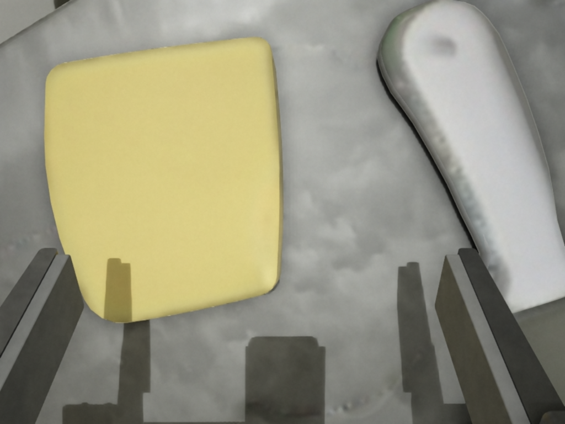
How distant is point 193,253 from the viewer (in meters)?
0.182

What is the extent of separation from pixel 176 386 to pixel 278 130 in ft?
0.335

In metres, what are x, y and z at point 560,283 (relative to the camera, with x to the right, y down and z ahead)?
(0.097, 0.025, 0.191)

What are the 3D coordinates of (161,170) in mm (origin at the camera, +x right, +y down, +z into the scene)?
(-40, -14, 180)

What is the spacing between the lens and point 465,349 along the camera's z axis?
0.381ft

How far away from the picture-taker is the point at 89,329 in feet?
0.671

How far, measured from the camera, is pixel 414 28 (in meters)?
0.190

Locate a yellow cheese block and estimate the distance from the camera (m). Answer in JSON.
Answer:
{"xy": [203, 167], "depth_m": 0.181}

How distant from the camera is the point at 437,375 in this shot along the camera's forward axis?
20.6 cm

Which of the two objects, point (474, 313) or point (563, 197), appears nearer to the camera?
point (474, 313)

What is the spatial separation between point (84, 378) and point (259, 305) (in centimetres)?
7.1

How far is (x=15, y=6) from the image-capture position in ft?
3.358

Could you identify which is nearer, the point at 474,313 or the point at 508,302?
the point at 474,313

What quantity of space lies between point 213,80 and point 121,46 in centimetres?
4.7

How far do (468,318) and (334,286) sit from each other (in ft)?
0.306

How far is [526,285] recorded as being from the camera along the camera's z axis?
0.191 meters

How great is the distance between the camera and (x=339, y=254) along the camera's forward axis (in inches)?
8.09

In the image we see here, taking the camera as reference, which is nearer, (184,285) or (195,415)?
(184,285)
